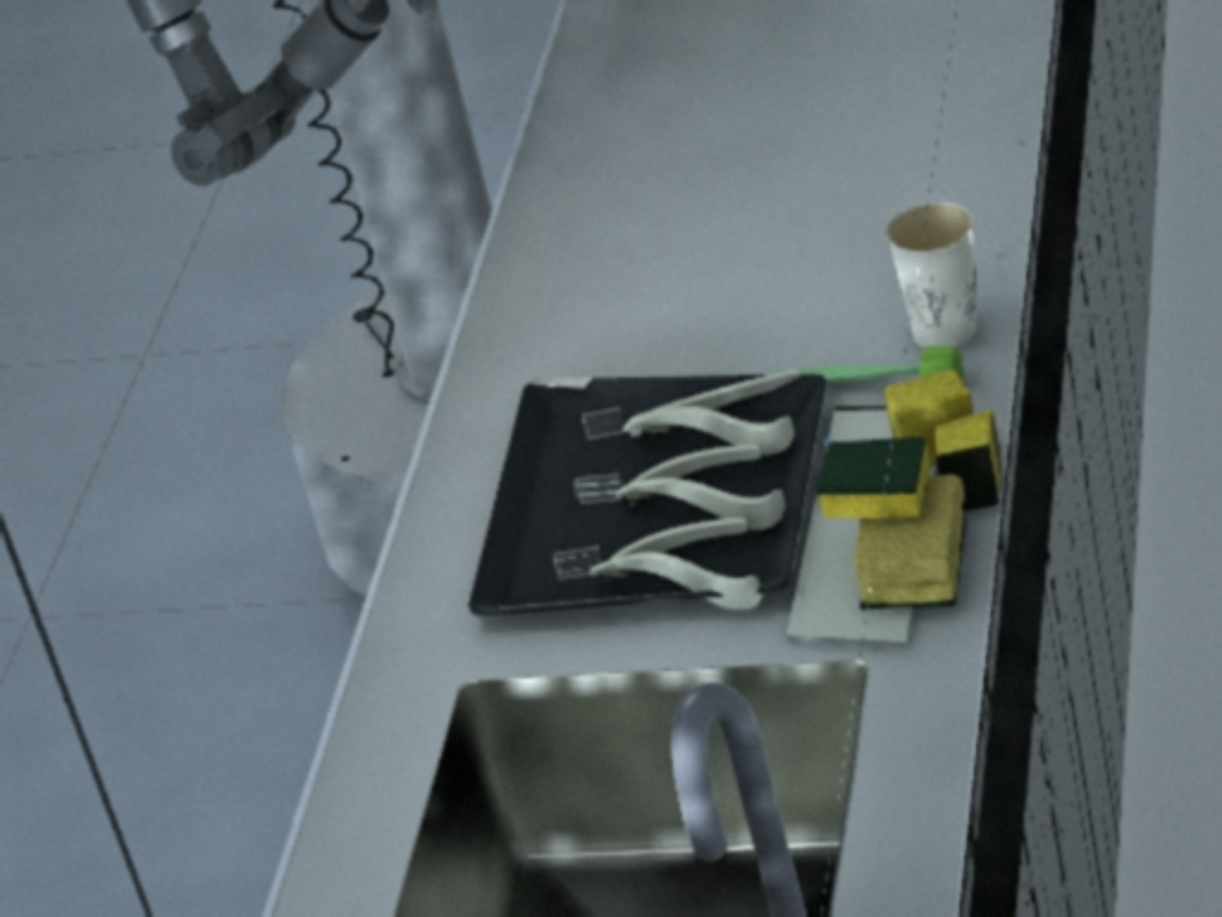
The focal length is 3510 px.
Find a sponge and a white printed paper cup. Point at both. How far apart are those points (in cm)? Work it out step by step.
Sponge: at (941, 598), depth ≈ 312.4 cm
White printed paper cup: at (943, 249), depth ≈ 337.1 cm
Gap in the image plane ≈ 32.6 cm
Depth gap = 337.1 - 312.4 = 24.7 cm
Distance = √(gap in the image plane² + depth gap²) = √(32.6² + 24.7²) = 40.9 cm
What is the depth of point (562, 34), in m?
4.125
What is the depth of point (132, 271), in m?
5.502
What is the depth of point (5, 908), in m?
4.330
